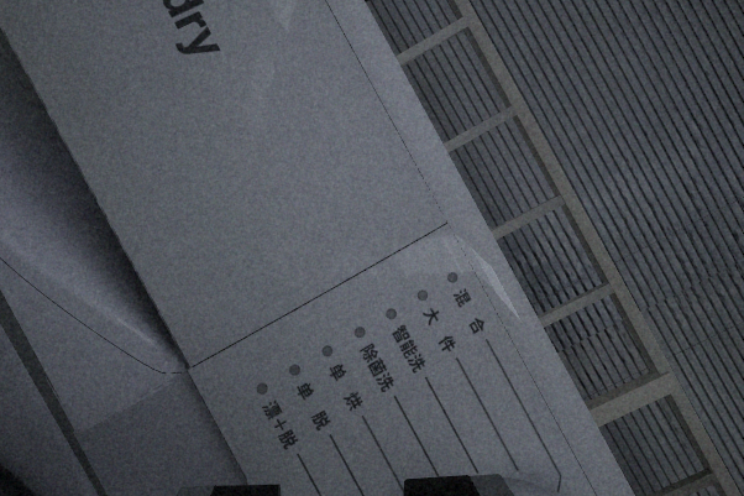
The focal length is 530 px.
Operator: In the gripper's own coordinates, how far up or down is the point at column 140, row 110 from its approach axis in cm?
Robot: up 7.7
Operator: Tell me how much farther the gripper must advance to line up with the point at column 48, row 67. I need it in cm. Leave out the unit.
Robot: 7.0
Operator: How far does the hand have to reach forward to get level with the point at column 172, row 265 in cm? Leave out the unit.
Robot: 6.8
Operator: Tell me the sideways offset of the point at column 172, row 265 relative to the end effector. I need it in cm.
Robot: left 4.5
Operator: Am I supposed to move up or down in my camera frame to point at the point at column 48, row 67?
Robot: up
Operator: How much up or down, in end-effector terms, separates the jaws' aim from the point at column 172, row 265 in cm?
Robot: up 3.3
